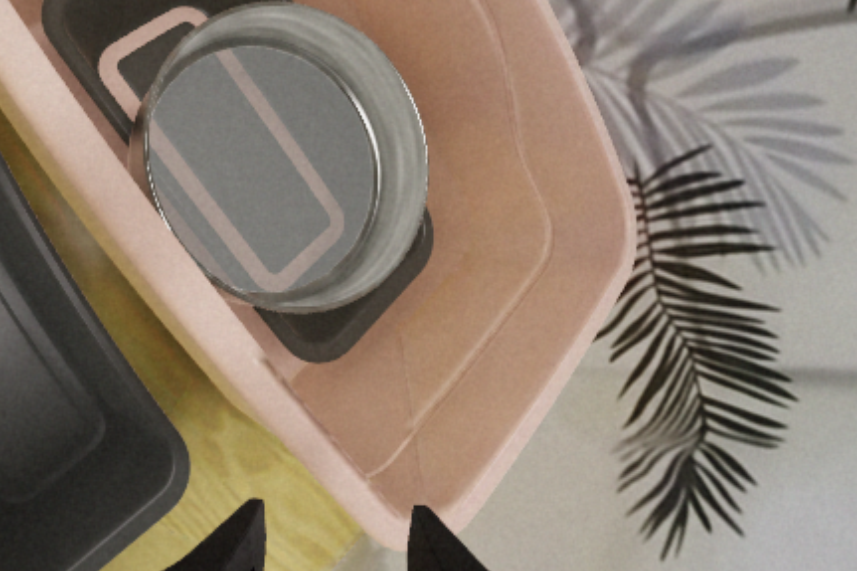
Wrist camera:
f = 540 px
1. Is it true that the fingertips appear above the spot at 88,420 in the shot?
no
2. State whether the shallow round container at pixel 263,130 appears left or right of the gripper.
left
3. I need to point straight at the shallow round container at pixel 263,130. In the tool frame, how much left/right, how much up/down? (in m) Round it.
left by 0.04 m; up by 0.08 m
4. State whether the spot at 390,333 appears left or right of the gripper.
right
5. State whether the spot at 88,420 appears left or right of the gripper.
left
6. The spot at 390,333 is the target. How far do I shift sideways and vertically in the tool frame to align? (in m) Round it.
right by 0.02 m; down by 0.04 m
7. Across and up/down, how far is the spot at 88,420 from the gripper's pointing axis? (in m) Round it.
left by 0.14 m; down by 0.07 m
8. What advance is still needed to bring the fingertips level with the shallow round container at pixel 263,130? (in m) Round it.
approx. 0.19 m
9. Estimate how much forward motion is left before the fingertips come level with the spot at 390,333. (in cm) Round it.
approx. 21 cm
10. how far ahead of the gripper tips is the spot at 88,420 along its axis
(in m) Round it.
approx. 0.15 m
